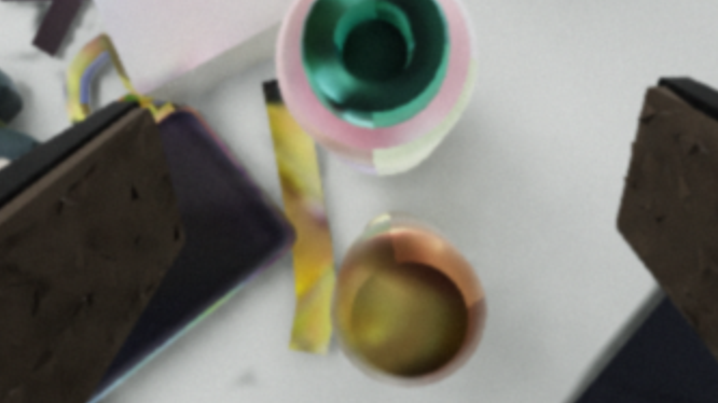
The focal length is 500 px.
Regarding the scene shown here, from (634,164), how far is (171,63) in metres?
0.167

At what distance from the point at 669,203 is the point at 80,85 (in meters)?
0.222

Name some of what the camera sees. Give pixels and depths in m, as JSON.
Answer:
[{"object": "golden brown cylinder", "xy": [423, 307], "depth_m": 0.107}, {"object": "pink green-topped cylinder", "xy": [376, 26], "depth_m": 0.113}]

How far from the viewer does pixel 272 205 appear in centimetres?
20.8

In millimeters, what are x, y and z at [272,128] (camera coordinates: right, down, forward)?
(-37, -32, 214)

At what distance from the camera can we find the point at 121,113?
73 mm

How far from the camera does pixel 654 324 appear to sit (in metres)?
0.597

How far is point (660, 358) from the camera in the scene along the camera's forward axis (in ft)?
1.997

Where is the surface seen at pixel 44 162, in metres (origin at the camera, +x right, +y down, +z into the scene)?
(-0.036, -0.005, 0.058)

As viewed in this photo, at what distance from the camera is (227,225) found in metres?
0.208

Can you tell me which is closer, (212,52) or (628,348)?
(212,52)

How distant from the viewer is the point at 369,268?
10.9 centimetres

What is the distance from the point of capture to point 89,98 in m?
0.221

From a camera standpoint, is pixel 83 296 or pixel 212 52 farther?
pixel 212 52

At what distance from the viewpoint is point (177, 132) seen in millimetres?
207

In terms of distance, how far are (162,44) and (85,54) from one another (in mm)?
45

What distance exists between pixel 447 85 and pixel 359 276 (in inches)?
1.88
